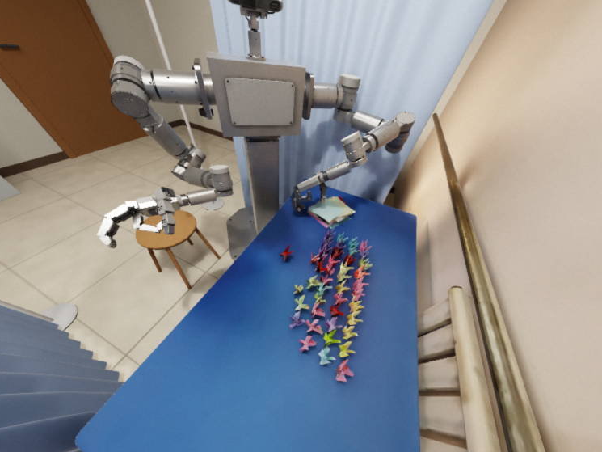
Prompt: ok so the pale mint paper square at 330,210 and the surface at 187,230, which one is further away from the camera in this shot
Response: I'd go with the surface at 187,230.

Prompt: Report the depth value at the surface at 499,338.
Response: Estimated at 35.6 centimetres.

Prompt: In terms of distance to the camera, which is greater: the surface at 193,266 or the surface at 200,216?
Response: The surface at 200,216 is the farther one.

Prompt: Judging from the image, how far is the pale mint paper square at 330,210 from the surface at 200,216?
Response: Around 151.8 centimetres, point to point.

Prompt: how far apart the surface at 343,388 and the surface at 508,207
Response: 72.2 centimetres

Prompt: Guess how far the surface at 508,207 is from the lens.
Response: It's roughly 53.9 centimetres from the lens.

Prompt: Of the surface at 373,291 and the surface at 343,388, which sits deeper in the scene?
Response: It would be the surface at 373,291.

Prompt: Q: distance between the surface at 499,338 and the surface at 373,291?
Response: My estimate is 34.2 centimetres.

